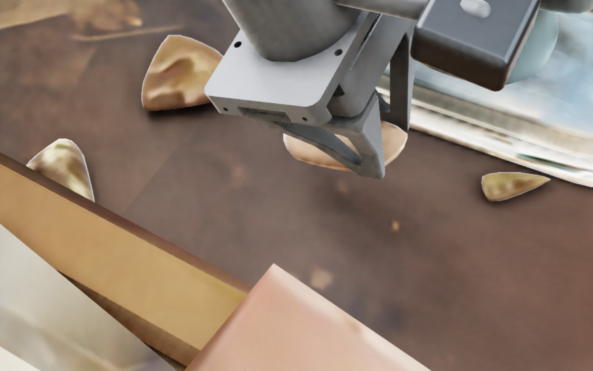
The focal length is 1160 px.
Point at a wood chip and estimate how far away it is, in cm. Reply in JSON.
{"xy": [521, 181], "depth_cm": 63.2}
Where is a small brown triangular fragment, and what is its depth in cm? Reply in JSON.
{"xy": [186, 78], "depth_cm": 68.8}
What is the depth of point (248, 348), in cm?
45.1
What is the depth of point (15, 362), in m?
0.372
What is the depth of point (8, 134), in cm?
68.9
